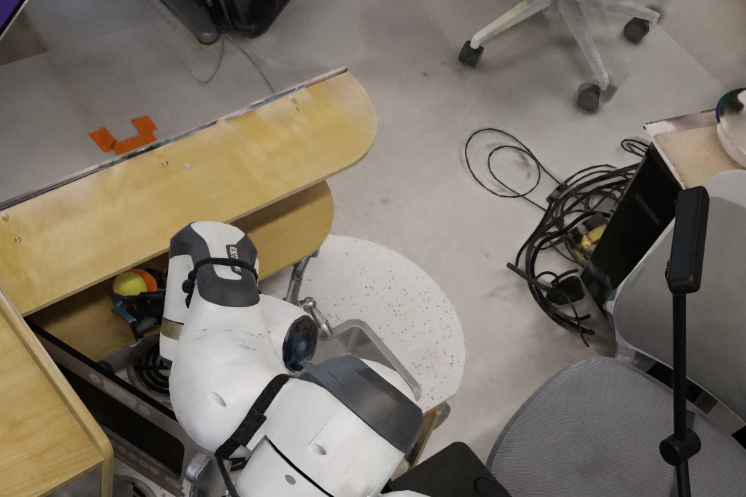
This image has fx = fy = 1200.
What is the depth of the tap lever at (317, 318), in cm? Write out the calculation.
Actual size ~ 7.5 cm
Endpoints: (305, 298), (329, 337)
Size in the image = sqrt((329 - 305)**2 + (337 - 298)**2) = 46 px
Distance = focal length * actual size / size in the image = 1200 * 7.5 / 46 = 195.7 cm
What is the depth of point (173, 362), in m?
1.14
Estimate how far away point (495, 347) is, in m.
2.77
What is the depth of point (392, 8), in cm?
343.7
